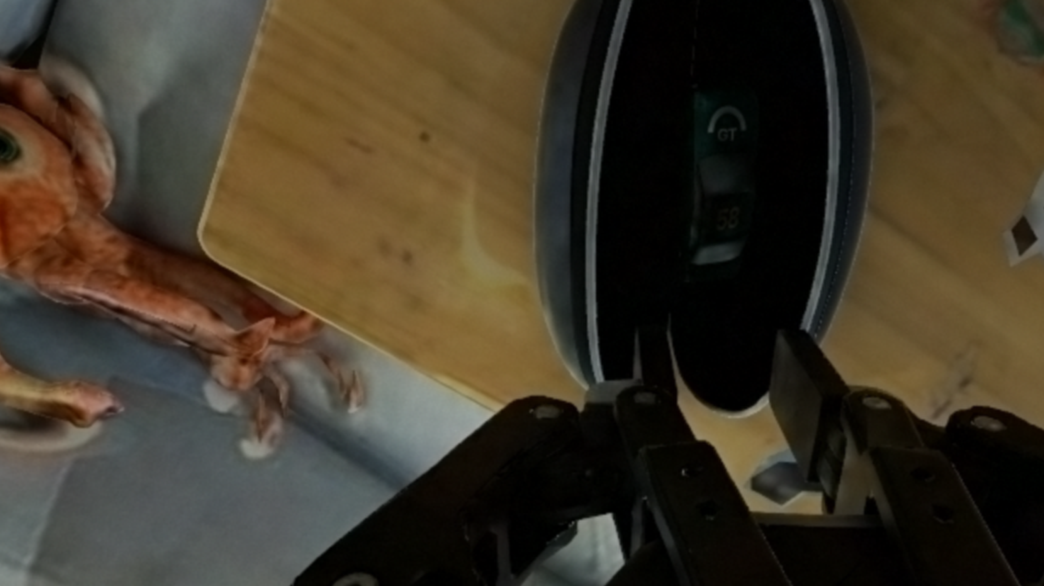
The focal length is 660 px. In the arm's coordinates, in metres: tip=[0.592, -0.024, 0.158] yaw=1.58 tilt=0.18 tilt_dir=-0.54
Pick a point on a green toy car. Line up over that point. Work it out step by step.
Green toy car: at (708, 143)
Going straight down, the gripper lands at: (708, 242)
Gap right in the image ~ -0.004 m
Gap up in the image ~ 0.033 m
Image right, in the arm's axes = (cos(yaw), sin(yaw)) = (cos(1.58), sin(1.58)) = (-0.009, 1.000)
Image up, in the arm's axes = (-sin(yaw), cos(yaw)) = (-1.000, -0.009)
Move = gap right * image right + gap up * image up = -0.004 * (-0.009, 1.000) + 0.033 * (-1.000, -0.009) = (-0.033, -0.004) m
Goal = tip + move = (0.592, -0.024) + (-0.033, -0.004) = (0.559, -0.028) m
Length of the move = sqrt((-0.033)**2 + (-0.004)**2) = 0.033 m
Lined up before moving (within 0.02 m)? 0.033 >= 0.02, so no
